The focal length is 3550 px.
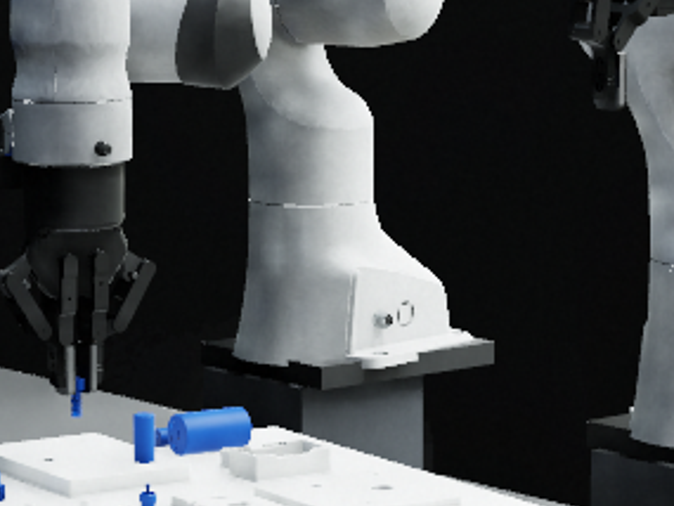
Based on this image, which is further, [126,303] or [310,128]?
[310,128]

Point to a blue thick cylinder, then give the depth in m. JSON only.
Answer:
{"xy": [192, 433], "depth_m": 2.741}

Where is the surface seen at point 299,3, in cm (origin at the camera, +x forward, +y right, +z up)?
(308.0, -3.3, 21.6)

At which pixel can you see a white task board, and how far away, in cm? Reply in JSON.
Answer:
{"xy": [228, 504], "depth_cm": 254.0}

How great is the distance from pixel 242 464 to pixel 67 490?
14.4 cm

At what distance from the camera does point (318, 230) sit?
311.1 cm

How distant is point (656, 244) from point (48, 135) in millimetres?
497

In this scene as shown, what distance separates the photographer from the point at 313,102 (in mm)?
3105

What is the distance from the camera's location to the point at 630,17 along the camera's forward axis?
7.530 ft

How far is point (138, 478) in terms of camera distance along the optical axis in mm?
2629

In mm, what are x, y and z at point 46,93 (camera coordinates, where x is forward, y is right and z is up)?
(2583, -211, 116)

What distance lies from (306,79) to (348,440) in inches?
12.62

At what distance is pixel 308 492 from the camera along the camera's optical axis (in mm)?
2576

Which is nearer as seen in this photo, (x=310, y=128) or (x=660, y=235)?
(x=660, y=235)

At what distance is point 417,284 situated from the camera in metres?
3.18

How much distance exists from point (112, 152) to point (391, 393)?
62.8 cm

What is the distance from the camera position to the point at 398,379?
315.9 cm

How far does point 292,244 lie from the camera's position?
3114 millimetres
